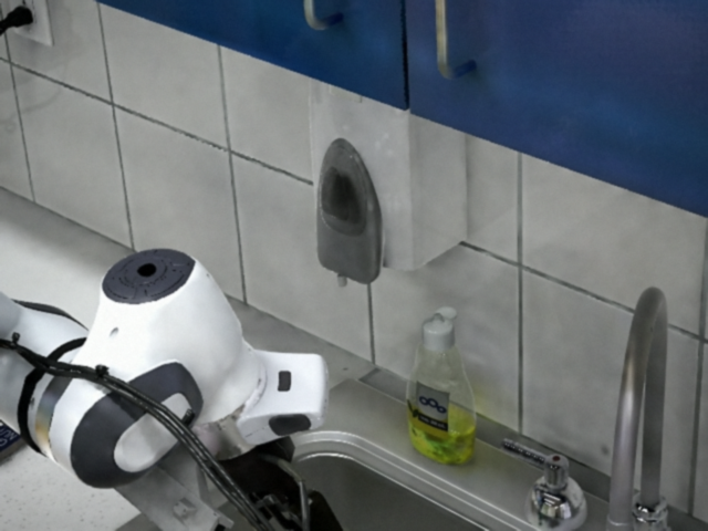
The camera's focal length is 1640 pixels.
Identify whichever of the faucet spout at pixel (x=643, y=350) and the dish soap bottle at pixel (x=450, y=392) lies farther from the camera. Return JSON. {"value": "dish soap bottle"}
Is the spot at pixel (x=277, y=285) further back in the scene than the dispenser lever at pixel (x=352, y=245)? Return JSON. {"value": true}
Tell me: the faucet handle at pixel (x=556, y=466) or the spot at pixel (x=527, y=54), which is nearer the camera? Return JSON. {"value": "spot at pixel (x=527, y=54)"}
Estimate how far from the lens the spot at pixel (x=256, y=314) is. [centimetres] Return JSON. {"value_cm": 190}
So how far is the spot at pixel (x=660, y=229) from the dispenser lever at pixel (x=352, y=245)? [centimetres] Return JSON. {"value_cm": 30}
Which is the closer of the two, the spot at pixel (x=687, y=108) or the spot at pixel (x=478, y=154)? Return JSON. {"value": "spot at pixel (x=687, y=108)"}
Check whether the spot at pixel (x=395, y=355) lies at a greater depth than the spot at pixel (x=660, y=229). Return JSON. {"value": true}
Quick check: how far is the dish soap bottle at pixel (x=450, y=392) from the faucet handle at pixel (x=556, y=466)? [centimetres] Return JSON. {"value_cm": 13}
